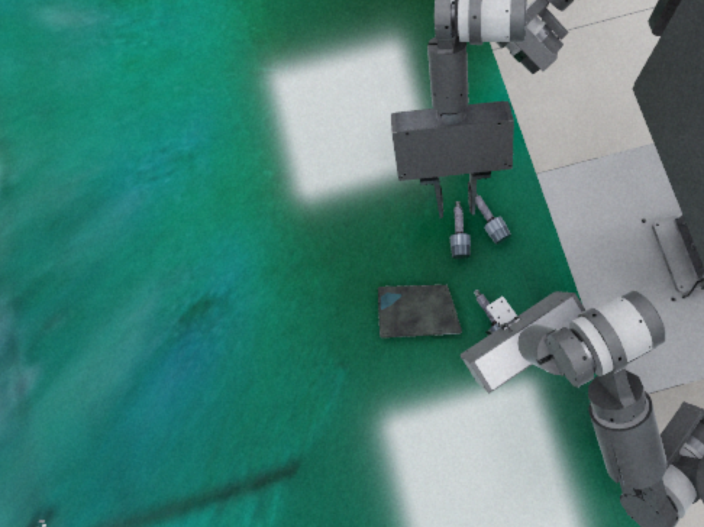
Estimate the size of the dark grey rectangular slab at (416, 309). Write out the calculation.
Actual span: about 11.8 cm
Edge pixels: (378, 312), (454, 308)
Span in pixels = sqrt((454 - 378)^2 + (312 - 308)^2) = 76 px
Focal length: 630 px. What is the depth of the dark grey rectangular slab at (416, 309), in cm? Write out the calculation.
Distance from the camera = focal length * actual span / span in pixels = 630 * 11.8 / 76 = 97.8 cm
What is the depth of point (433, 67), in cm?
75.3
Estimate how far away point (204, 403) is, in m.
0.962
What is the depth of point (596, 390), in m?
0.674
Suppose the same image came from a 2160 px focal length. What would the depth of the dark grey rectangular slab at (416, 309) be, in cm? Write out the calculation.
Distance from the camera = focal length * actual span / span in pixels = 2160 * 11.8 / 76 = 335.4 cm
